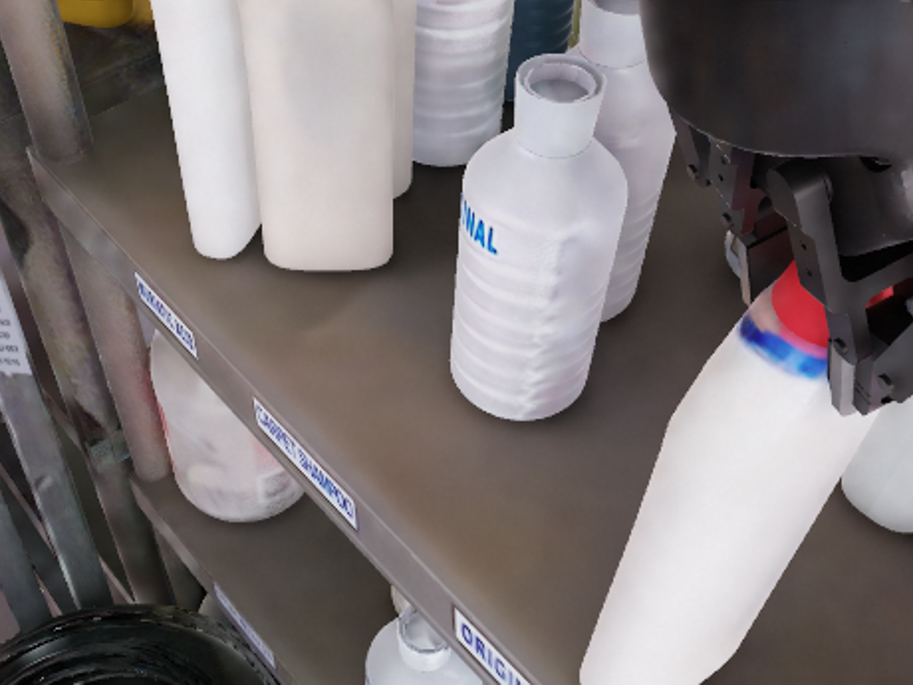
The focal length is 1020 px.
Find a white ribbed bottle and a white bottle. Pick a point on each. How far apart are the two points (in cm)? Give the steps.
White ribbed bottle: at (515, 340), depth ~ 55.8 cm
White bottle: at (306, 68), depth ~ 57.8 cm
Offset in the image plane ~ 19.2 cm
Depth offset = 57.8 - 55.8 = 2.0 cm
Distance = sqrt(offset in the image plane**2 + depth offset**2) = sqrt(19.2**2 + 2.0**2) = 19.3 cm
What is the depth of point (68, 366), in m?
1.03
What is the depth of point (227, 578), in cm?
100.9
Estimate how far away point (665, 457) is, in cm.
34.0
